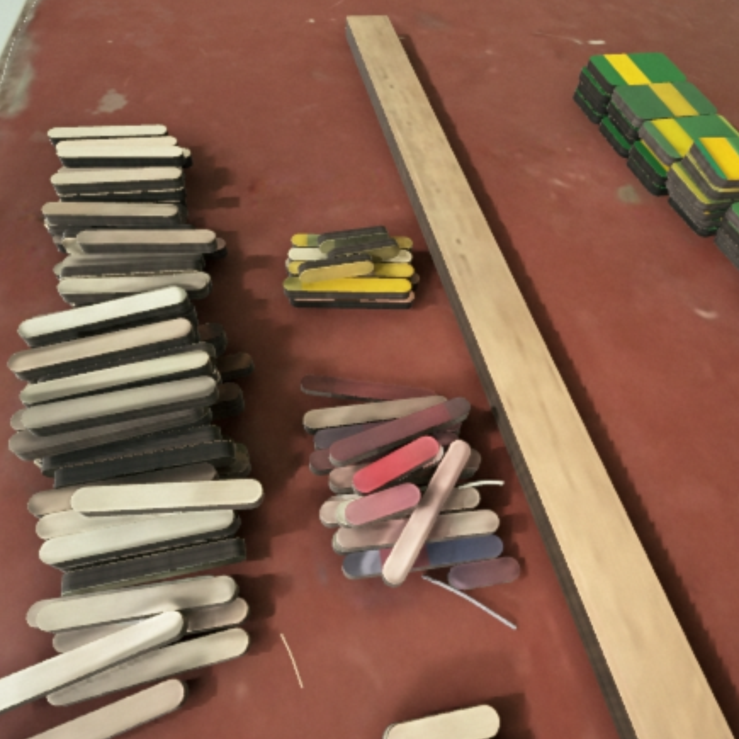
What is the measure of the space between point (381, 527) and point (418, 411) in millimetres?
38

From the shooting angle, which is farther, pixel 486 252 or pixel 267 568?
pixel 486 252

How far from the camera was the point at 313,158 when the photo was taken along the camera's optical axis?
25.7 cm

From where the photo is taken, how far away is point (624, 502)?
6.74 inches

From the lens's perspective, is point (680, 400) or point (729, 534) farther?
point (680, 400)

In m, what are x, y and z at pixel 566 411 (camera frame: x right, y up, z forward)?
(0.067, -0.015, 0.176)

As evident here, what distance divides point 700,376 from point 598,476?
76 millimetres

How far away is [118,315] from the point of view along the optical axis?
16.5 cm

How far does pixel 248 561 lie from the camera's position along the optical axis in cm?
15.4

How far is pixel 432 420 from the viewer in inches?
6.51

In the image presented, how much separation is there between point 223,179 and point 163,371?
0.13m

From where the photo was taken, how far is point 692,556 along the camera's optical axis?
0.16 meters

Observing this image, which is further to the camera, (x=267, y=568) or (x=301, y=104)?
(x=301, y=104)

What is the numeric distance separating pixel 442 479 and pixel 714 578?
92mm

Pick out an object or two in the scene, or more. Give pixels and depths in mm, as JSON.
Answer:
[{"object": "tan yellow stick", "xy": [316, 274], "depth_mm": 197}, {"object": "off-white stick", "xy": [99, 546], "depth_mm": 137}, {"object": "light wooden strip", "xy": [634, 668], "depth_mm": 134}, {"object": "beige stick", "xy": [473, 520], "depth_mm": 153}]

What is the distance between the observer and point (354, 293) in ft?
0.66

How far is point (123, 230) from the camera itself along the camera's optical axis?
0.20 meters

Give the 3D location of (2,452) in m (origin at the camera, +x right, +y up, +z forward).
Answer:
(-0.114, -0.026, 0.167)
